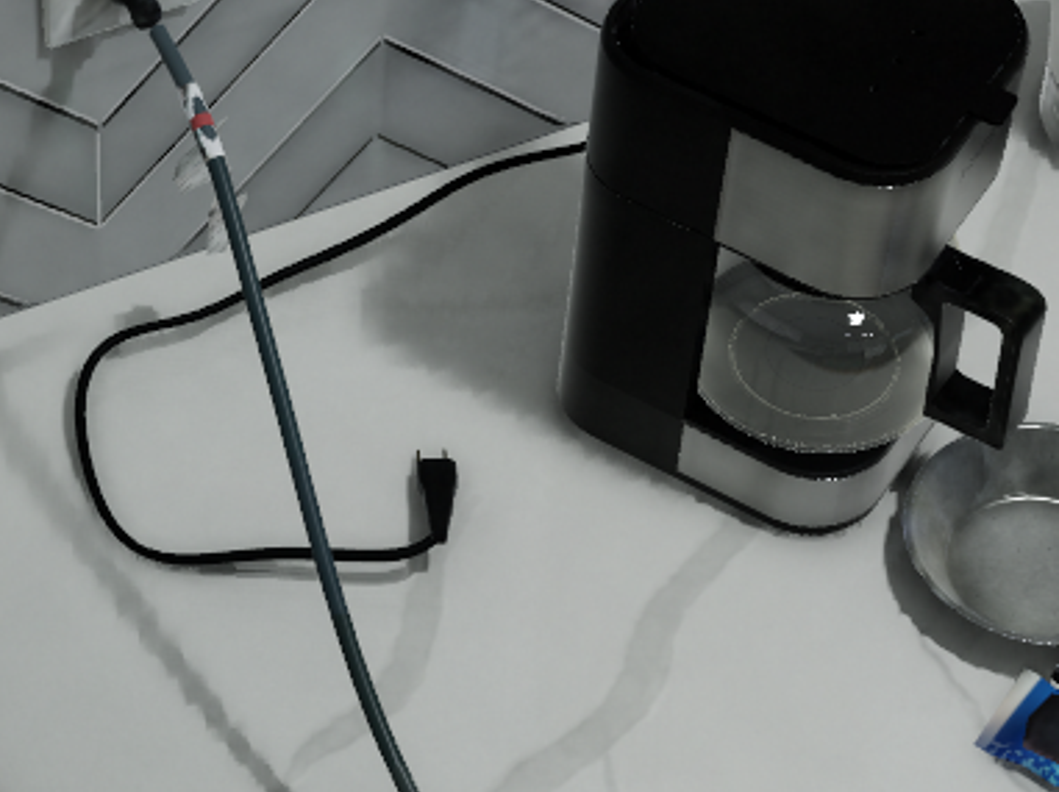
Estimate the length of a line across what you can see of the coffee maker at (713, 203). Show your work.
True size: about 16.5 cm
Opposite edges: (584, 170), (936, 261)
Size in pixels = sqrt((936 - 584)^2 + (261 - 170)^2) = 364 px
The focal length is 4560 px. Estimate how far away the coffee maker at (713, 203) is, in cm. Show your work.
Depth = focal length * true size / size in pixels = 4560 * 16.5 / 364 = 206.7 cm
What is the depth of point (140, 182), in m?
2.193
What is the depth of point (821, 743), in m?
2.073
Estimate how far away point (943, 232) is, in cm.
201.8
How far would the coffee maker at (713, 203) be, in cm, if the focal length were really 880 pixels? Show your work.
Depth = focal length * true size / size in pixels = 880 * 16.5 / 364 = 39.9 cm
